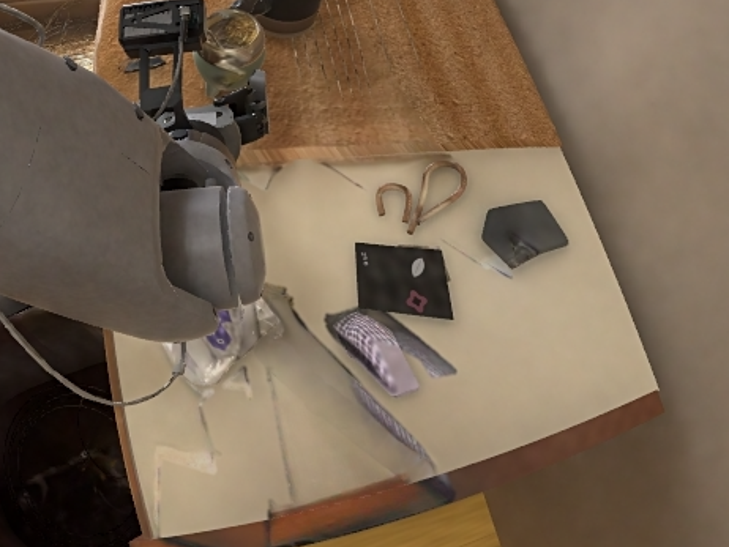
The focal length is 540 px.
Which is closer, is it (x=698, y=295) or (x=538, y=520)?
(x=698, y=295)

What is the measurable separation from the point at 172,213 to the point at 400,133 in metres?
0.392

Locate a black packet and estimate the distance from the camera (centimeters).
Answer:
(388, 270), 56.3 centimeters

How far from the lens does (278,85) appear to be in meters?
0.615

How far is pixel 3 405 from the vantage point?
103.6 centimetres

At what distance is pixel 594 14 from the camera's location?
0.617 meters

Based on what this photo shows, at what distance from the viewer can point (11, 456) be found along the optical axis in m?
1.003

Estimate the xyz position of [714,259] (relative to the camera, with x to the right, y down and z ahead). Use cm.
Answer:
(39.0, -0.6, 51.2)

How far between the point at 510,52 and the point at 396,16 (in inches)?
7.13

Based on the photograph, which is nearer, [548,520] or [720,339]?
[720,339]

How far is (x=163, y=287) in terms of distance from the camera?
0.812 ft

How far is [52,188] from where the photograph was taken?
182mm

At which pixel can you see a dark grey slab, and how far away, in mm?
[527, 230], 611 mm

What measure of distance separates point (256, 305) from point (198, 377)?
9.1cm

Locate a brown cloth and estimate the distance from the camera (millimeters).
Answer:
(431, 109), 651 millimeters

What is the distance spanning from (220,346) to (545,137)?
493 mm

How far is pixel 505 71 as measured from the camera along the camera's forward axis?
712 millimetres

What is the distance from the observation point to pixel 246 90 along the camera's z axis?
0.449m

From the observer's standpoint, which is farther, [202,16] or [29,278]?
[202,16]

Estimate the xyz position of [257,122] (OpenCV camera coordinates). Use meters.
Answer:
(-0.094, -0.126, 0.440)
